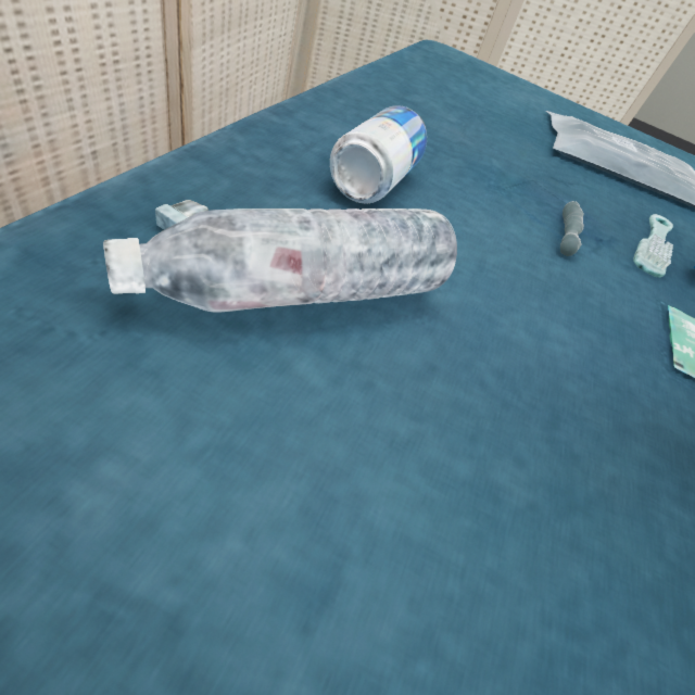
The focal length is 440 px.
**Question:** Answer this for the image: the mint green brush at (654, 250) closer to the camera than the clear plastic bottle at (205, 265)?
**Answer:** no

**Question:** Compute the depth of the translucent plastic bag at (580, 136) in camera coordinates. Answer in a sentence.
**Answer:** The depth of the translucent plastic bag at (580, 136) is 69.2 centimetres.

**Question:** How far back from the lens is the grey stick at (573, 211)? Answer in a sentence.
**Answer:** The photo places the grey stick at (573, 211) at a depth of 50.8 centimetres.

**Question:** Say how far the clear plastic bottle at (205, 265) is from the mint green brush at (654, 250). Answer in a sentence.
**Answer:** Going straight from the clear plastic bottle at (205, 265) to the mint green brush at (654, 250) covers 49.8 centimetres.

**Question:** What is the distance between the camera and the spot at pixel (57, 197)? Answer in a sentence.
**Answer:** The photo places the spot at pixel (57, 197) at a depth of 65.8 centimetres.

